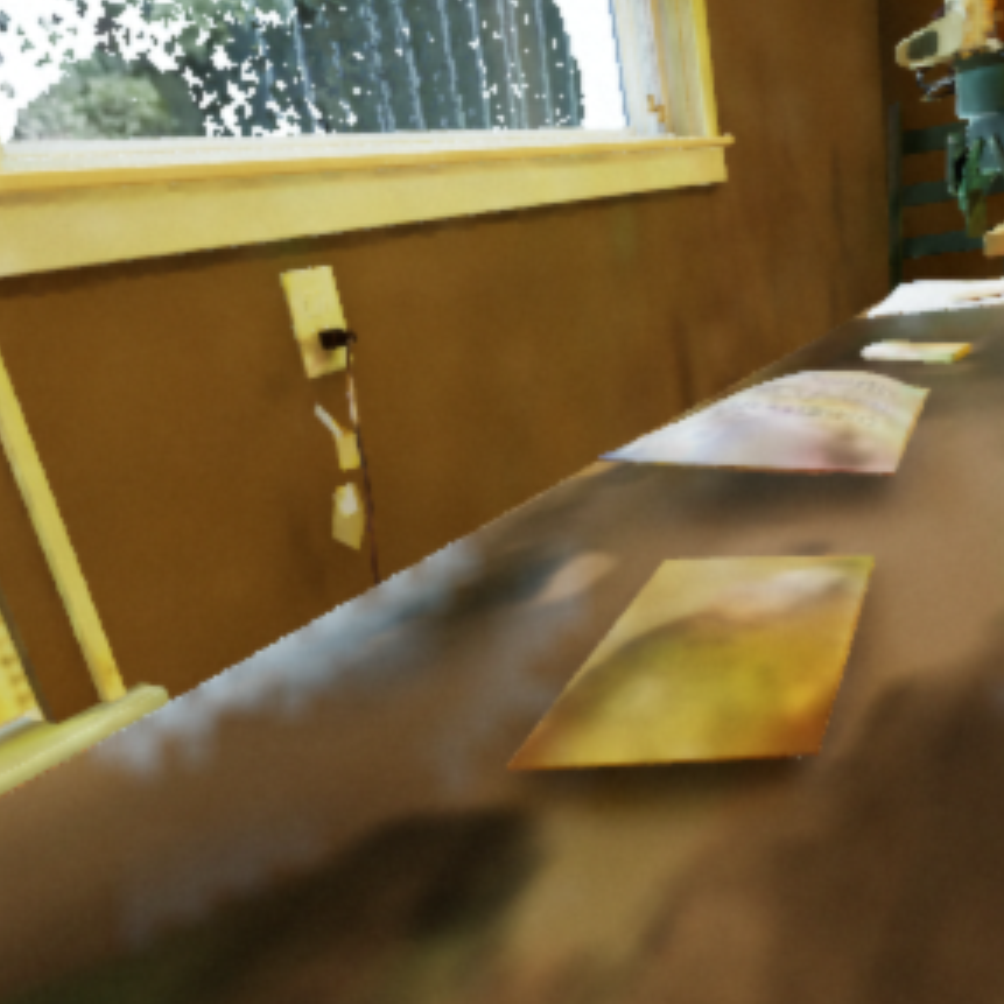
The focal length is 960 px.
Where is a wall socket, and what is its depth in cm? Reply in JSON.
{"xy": [316, 299], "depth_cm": 110.3}
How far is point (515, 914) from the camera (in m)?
0.209
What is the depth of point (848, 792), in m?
0.232
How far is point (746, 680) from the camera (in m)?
0.258
